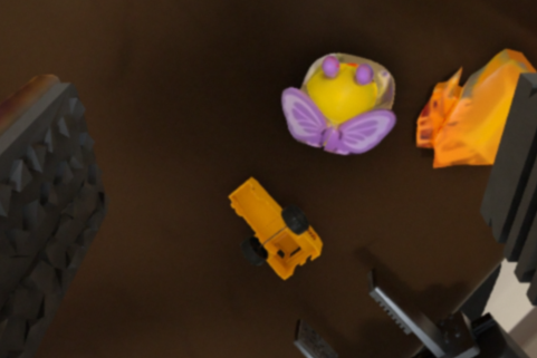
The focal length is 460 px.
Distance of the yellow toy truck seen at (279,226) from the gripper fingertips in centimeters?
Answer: about 24.6 centimeters
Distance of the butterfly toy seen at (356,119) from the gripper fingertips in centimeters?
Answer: about 18.4 centimeters
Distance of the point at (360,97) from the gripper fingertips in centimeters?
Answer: about 18.4 centimeters
